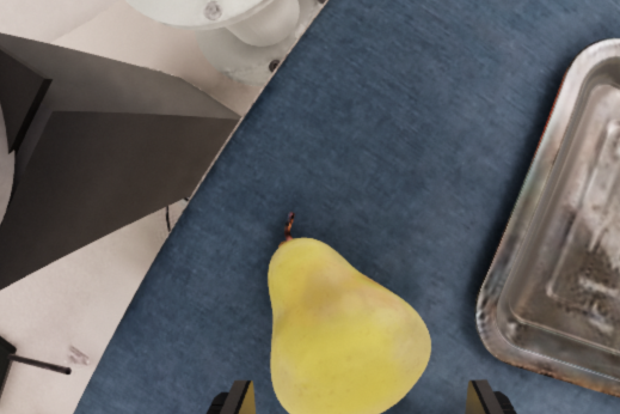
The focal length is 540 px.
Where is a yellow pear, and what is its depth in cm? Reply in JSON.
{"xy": [330, 378], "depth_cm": 22.0}
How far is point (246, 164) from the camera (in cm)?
27.1
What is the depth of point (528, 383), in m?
0.308
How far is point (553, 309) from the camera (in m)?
0.293
